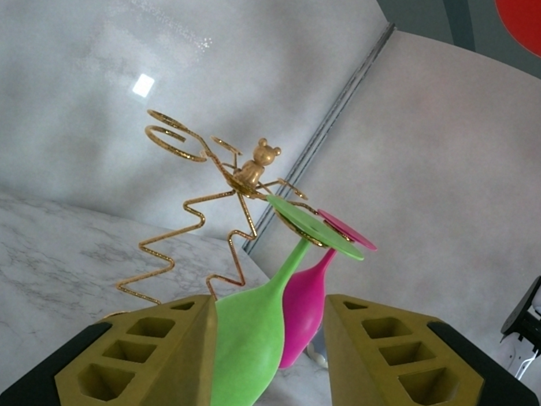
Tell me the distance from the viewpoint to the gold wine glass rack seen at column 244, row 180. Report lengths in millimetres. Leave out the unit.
282
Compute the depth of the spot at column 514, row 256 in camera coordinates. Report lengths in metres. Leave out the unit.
0.512
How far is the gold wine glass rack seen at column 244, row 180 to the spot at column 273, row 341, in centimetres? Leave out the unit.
15.6
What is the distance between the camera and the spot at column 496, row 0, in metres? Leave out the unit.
0.062
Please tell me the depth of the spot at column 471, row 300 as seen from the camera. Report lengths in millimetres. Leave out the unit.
555
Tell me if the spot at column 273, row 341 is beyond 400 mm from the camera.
no
